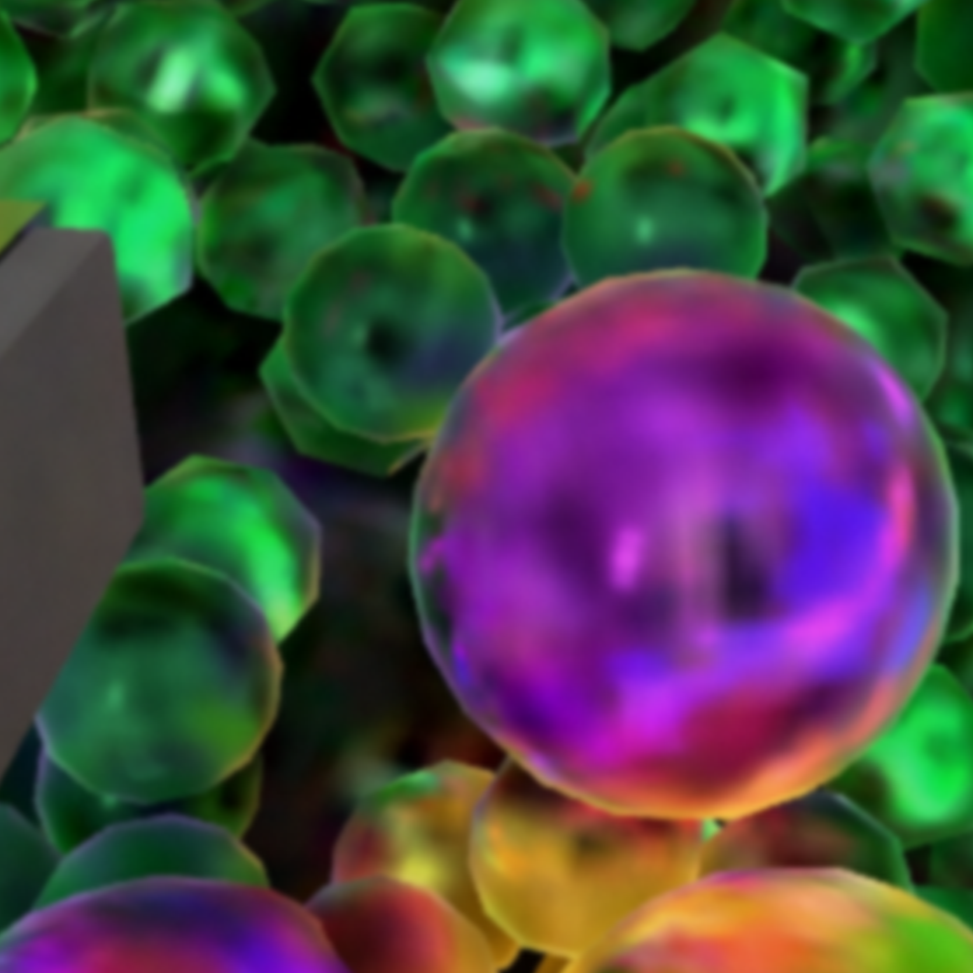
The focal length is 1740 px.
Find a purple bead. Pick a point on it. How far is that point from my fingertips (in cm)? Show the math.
Where the fingertips would meet: at (606, 380), depth ~ 7.7 cm
Purple bead: at (715, 645), depth ~ 8.2 cm
Forward = object depth - fingertip depth = 8.2 - 7.7 = 0.5 cm
Right of the fingertips ~ 0.5 cm
Down from the fingertips ~ 1.2 cm
Distance = sqrt(forward**2 + right**2 + down**2) = sqrt(0.5**2 + 0.5**2 + 1.2**2) = 1.4 cm
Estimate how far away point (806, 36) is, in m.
0.145
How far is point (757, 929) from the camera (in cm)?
7.9
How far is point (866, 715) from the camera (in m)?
0.087
